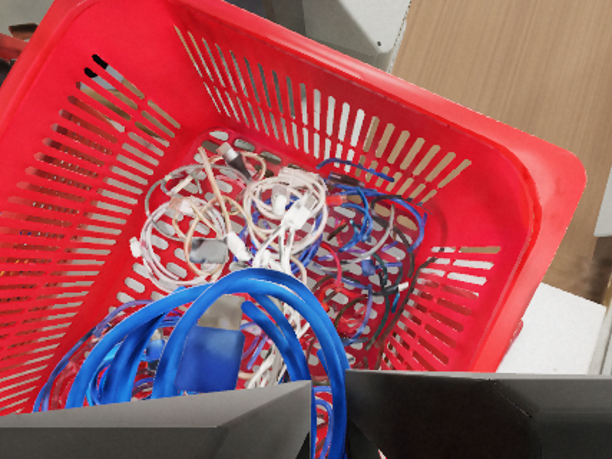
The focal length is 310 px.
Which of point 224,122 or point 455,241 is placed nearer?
point 455,241

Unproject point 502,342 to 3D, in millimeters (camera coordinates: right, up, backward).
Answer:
(91, -52, -140)

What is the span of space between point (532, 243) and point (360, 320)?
15.1 cm

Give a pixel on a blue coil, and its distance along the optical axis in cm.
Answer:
(221, 347), 7.7 cm

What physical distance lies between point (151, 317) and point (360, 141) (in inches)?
6.75

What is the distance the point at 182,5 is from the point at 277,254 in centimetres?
16.2

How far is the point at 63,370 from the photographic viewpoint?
277mm

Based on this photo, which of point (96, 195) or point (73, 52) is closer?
point (73, 52)

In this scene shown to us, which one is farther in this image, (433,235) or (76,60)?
(433,235)

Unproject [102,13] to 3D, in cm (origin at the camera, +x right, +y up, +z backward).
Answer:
(-11.2, 11.9, -17.9)

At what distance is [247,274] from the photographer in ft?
0.245

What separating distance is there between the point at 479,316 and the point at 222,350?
0.430ft

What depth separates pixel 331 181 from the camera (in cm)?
26.4

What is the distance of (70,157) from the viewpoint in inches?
8.12

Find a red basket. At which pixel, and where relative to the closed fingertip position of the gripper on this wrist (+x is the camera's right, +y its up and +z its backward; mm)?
[6,147], offset (-163, 90, -87)

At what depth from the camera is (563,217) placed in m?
0.140

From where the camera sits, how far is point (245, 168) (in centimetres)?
26.8

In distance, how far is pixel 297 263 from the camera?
0.241m

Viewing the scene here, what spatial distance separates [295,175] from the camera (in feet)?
0.832
